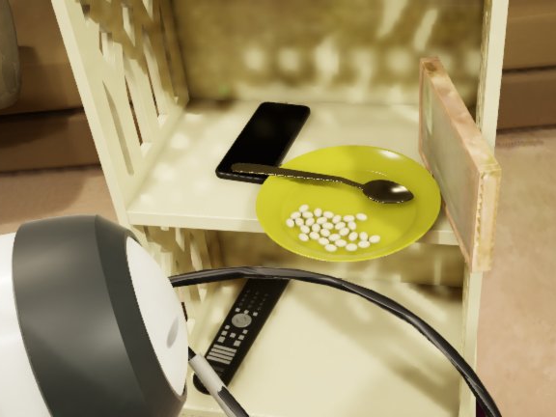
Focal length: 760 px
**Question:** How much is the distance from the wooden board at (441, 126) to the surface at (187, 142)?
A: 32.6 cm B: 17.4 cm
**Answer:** A: 32.6 cm

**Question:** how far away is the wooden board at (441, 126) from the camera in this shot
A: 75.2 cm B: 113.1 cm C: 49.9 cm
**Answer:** A: 75.2 cm

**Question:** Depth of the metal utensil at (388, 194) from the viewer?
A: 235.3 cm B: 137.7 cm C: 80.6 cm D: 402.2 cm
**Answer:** C: 80.6 cm

